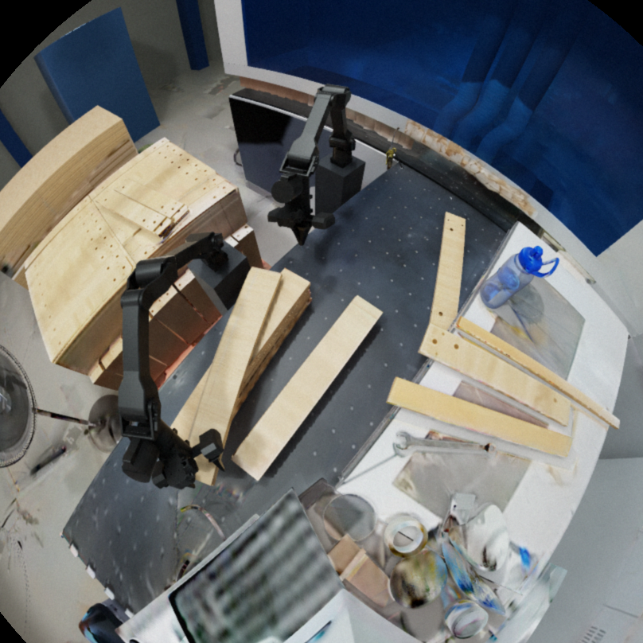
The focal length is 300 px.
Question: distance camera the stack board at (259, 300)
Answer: about 29.8 inches

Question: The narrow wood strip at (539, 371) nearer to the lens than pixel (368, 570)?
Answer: no

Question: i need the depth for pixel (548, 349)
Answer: about 29.9 inches

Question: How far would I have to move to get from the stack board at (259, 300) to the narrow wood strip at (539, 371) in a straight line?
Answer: about 33.0 inches

